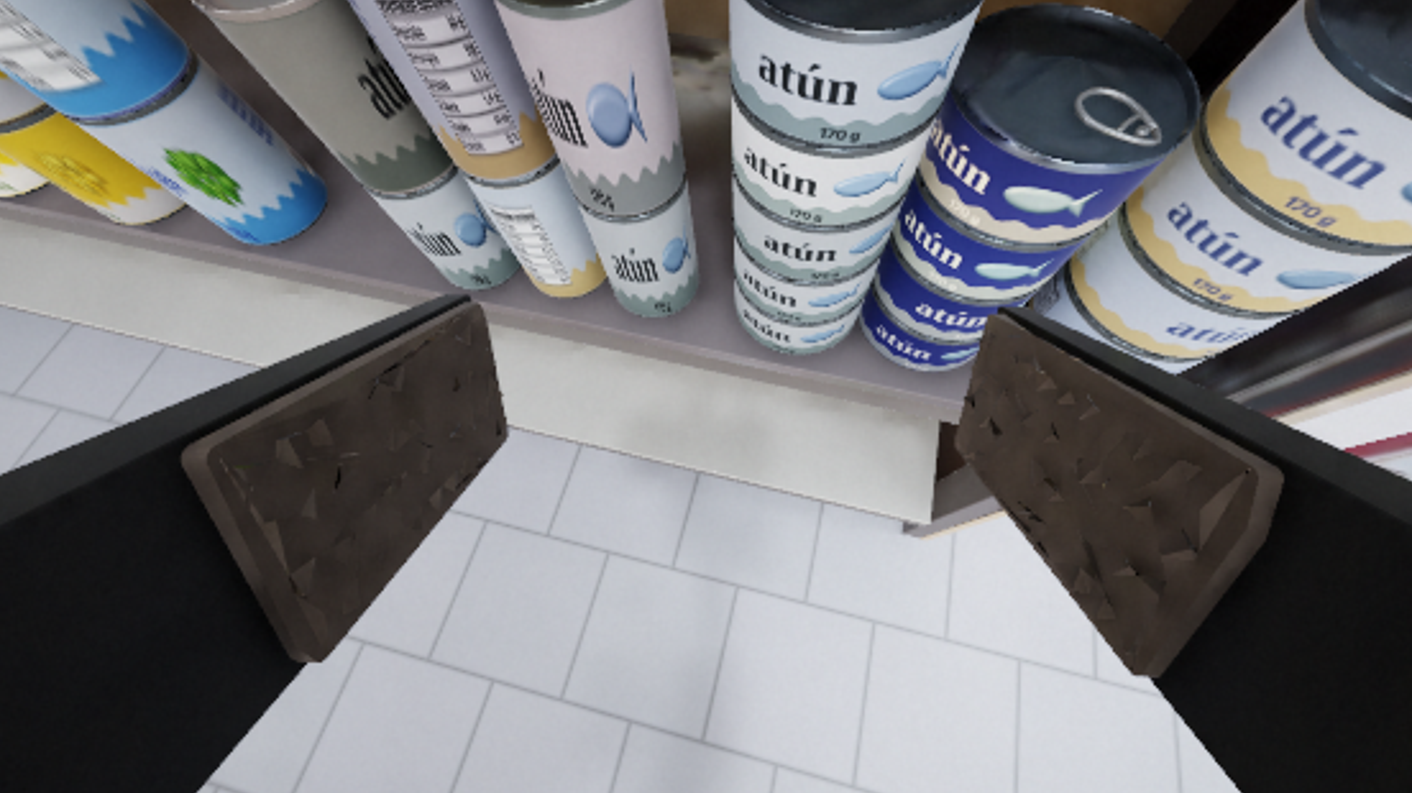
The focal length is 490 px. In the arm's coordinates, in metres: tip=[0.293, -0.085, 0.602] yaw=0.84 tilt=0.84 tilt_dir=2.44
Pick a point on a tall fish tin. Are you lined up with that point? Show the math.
Tall fish tin: pixel (594, 111)
Going straight down, the gripper lands at: (740, 573)
Offset right in the picture ~ -0.057 m
Offset up in the picture ~ 0.138 m
Picture right, in the arm's axes = (cos(yaw), sin(yaw)) = (cos(0.84), sin(0.84)) = (0.667, 0.745)
Picture up, in the arm's axes = (-sin(yaw), cos(yaw)) = (-0.745, 0.667)
Move = offset right * picture right + offset up * picture up = -0.057 * (0.667, 0.745) + 0.138 * (-0.745, 0.667) = (-0.141, 0.050) m
Target = tip + move = (0.293, -0.085) + (-0.141, 0.050) = (0.152, -0.035) m
Length of the move = sqrt((-0.141)**2 + 0.050**2) = 0.150 m
Lined up (within 0.02 m)? 0.150 >= 0.02, so no
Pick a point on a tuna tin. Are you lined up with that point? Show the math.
Tuna tin: pixel (868, 19)
Going straight down, the gripper lands at: (740, 573)
Offset right in the picture ~ 0.038 m
Offset up in the picture ~ 0.125 m
Picture right, in the arm's axes = (cos(yaw), sin(yaw)) = (cos(0.84), sin(0.84)) = (0.667, 0.745)
Picture up, in the arm's axes = (-sin(yaw), cos(yaw)) = (-0.745, 0.667)
Move = offset right * picture right + offset up * picture up = 0.038 * (0.667, 0.745) + 0.125 * (-0.745, 0.667) = (-0.068, 0.112) m
Target = tip + move = (0.293, -0.085) + (-0.068, 0.112) = (0.225, 0.027) m
Length of the move = sqrt((-0.068)**2 + 0.112**2) = 0.131 m
Lined up (within 0.02 m)? 0.131 >= 0.02, so no
